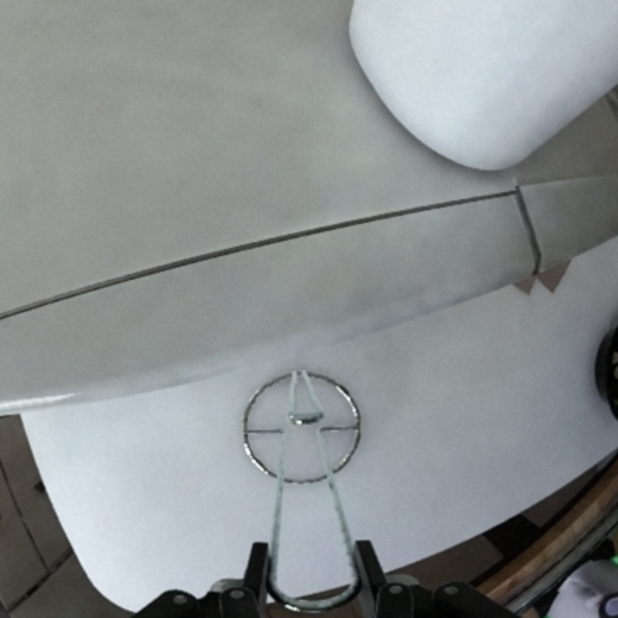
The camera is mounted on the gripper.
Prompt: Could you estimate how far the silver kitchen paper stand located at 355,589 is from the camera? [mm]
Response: Approx. 114 millimeters.

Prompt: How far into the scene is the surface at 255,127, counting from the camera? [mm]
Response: Approx. 120 millimeters.

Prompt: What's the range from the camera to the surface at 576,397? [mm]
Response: Approx. 443 millimeters.

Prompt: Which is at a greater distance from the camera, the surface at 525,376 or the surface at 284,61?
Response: The surface at 525,376.

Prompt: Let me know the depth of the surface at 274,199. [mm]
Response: Approx. 119 millimeters.

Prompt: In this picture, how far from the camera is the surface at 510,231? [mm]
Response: Approx. 124 millimeters.

